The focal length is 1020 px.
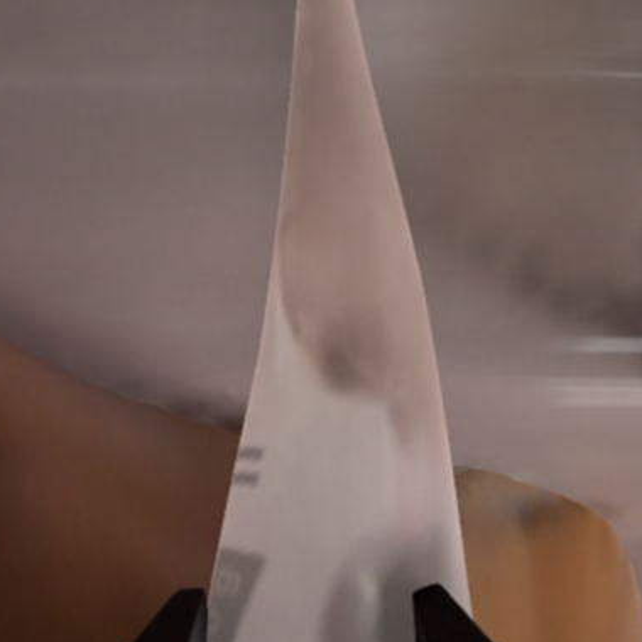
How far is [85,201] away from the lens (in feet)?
0.598

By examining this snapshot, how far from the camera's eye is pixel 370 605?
0.337 feet

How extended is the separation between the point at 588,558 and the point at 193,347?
0.102 m

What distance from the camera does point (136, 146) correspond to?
0.182 meters

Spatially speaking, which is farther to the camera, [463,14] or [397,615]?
[463,14]

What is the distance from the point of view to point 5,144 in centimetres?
18.3

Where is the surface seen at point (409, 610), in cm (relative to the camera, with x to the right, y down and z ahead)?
(0.9, 2.9, 10.4)

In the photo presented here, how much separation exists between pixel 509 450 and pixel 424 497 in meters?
0.096

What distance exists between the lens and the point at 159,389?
18.6cm

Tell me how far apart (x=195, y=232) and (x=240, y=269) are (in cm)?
1.1

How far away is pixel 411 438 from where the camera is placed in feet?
0.361

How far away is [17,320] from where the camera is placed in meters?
0.183

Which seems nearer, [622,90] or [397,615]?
[397,615]

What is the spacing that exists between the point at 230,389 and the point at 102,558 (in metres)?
0.065

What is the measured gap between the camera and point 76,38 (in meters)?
0.177

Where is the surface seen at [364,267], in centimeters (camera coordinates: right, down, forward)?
(0.5, -0.6, 11.6)

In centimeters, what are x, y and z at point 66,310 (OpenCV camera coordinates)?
(-4.6, -0.2, 18.2)

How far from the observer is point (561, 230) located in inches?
7.05

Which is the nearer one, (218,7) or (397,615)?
(397,615)

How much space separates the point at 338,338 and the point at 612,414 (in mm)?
92

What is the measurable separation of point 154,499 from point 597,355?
8.2 centimetres
